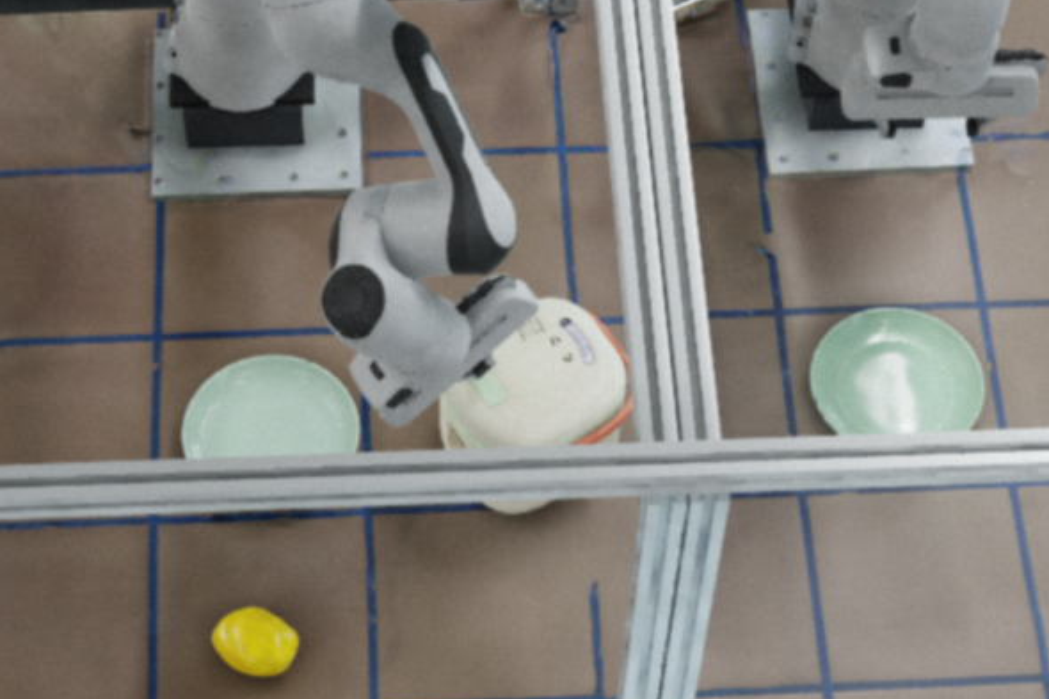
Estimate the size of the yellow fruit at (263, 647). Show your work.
True size ≈ 8.9 cm
Edges: (220, 621), (289, 663)
Size in pixels = √((289 − 220)² + (663 − 621)²) = 81 px
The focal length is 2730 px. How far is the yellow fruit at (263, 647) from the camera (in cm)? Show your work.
Distance from the camera = focal length × true size ÷ size in pixels = 2730 × 8.9 ÷ 81 = 300.0 cm
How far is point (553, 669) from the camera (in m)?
2.95
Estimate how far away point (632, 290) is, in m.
2.14
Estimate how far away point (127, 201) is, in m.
3.25
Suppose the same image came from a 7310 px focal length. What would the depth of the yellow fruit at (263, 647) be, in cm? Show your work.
Distance from the camera = focal length × true size ÷ size in pixels = 7310 × 8.9 ÷ 81 = 803.2 cm
